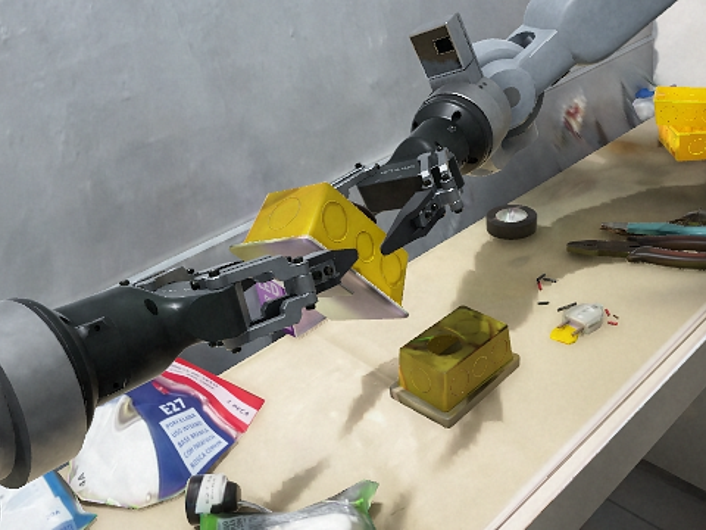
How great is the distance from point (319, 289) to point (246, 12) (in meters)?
0.412

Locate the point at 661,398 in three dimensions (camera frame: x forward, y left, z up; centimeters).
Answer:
(65.8, -29.3, -12.7)

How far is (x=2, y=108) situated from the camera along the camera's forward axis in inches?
22.05

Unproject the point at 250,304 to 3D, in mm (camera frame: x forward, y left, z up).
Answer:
(783, 115, -44)

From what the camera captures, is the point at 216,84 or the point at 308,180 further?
the point at 308,180

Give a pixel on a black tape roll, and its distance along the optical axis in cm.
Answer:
(506, 227), 88.9 cm

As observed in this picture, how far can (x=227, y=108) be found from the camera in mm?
702

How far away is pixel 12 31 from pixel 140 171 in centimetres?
15.8

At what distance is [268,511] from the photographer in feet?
1.794

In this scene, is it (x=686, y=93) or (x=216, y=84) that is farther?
(x=686, y=93)

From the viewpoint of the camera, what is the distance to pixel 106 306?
318mm

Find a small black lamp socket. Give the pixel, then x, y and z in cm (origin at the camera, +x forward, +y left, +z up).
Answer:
(222, 496), at (54.4, 10.1, -18.0)

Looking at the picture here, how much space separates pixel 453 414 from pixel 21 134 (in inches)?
17.18

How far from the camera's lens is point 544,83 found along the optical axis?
0.623 metres

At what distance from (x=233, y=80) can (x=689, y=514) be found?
1.367 meters

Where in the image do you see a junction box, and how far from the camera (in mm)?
[475,359], 633 mm

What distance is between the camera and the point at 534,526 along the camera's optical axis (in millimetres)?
542

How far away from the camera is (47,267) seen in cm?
62.3

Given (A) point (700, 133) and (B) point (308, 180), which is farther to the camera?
(A) point (700, 133)

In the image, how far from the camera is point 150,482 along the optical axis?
0.583 meters
